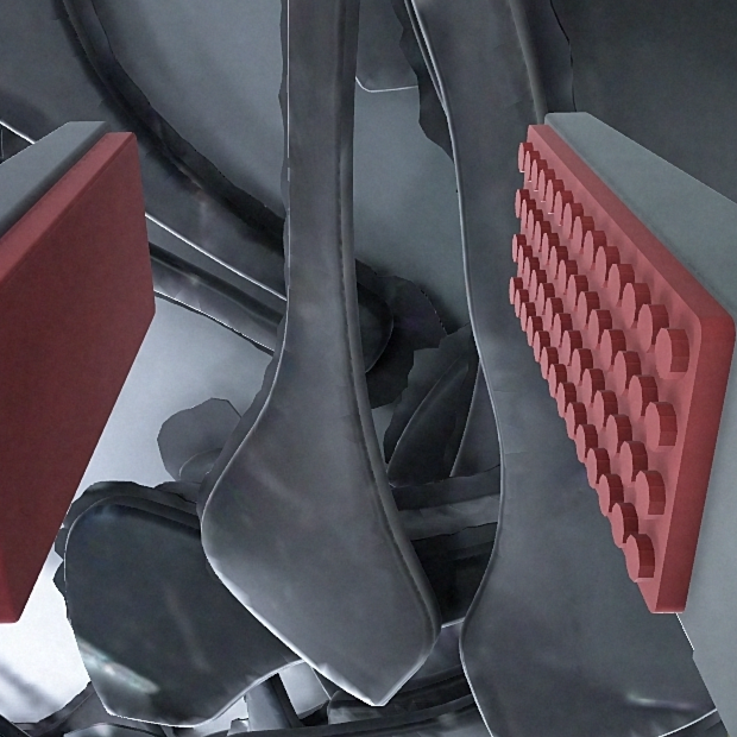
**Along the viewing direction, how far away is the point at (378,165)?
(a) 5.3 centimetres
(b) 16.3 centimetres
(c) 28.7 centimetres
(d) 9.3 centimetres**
c

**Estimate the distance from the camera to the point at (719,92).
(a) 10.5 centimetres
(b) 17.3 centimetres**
b

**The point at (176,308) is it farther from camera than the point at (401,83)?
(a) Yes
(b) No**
a

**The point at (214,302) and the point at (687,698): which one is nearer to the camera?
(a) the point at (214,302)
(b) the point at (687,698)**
b

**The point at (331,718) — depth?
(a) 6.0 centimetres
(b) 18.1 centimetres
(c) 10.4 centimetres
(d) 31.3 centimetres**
d

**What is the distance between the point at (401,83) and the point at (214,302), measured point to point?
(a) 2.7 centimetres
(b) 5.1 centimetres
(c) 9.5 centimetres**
c

